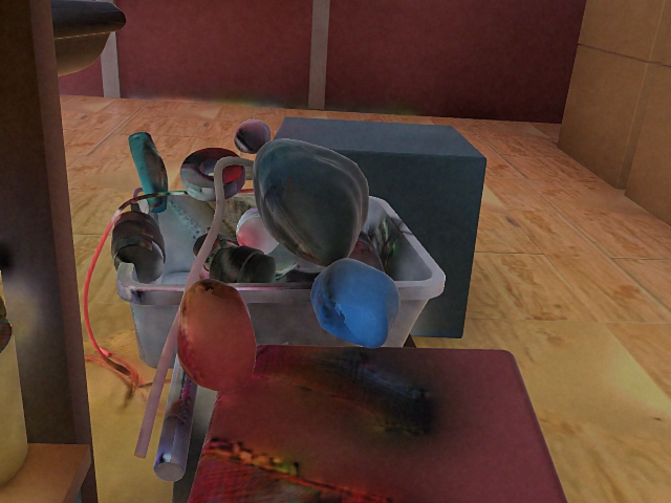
### So how far away from us is the cable seen at (155, 390) in this picture (centimetres)? Number only.
50.5

### Camera-to-red wire seen at (125, 371) range (centimetres)? Number only.
83.4

### In this picture, how far from the camera is pixel (52, 228) (centimetres)? Number only.
47.0

### Work out how far the cable seen at (155, 390) is from the red wire seen at (125, 371). (Unit: centimetres) Number only.
35.8

### I need to know if pixel (444, 459) is closer than 20cm to the camera. True or false?
false

### Relative to the camera, is pixel (345, 168) farther off than pixel (11, 468)? True or false?
true

### What's the z-distance of pixel (50, 312) from the camera (centimetres)? Number only.
49.4

